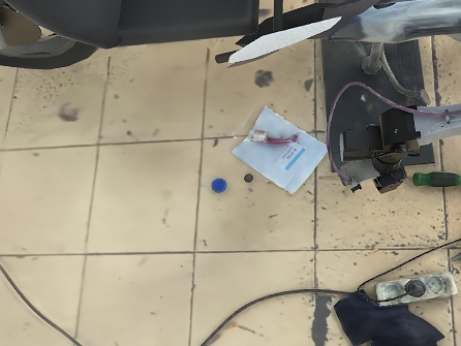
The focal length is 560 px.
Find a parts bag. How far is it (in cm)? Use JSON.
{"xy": [265, 140], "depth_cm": 138.8}
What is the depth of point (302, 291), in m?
1.287
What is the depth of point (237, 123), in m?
1.463
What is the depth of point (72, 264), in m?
1.438
